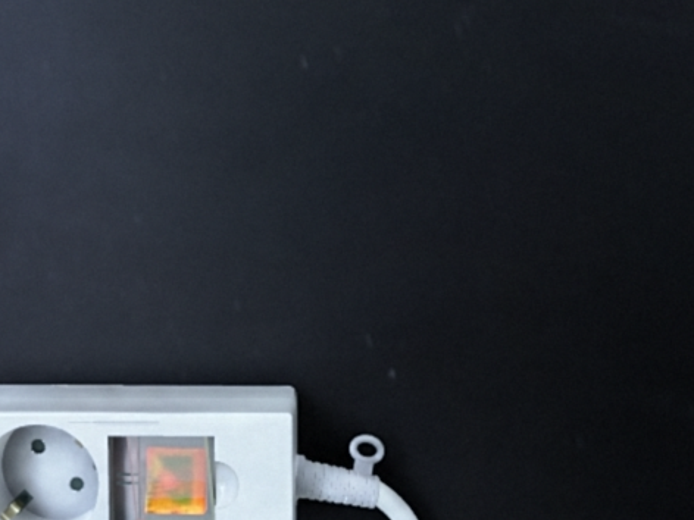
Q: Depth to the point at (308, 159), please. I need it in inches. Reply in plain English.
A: Looking through the camera, the point at (308, 159) is about 10.9 in away.
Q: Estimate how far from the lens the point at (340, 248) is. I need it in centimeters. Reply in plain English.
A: The point at (340, 248) has a depth from the camera of 27.9 cm.
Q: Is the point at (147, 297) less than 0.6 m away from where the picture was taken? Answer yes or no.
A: yes
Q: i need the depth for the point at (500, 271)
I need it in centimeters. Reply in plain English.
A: Relative to the camera, the point at (500, 271) sits at a depth of 28.2 cm.
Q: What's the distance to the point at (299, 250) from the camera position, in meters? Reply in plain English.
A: The point at (299, 250) has a depth from the camera of 0.278 m.
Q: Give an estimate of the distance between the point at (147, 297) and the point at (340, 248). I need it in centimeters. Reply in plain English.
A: The point at (340, 248) lies at a distance from the point at (147, 297) of about 7.5 cm.
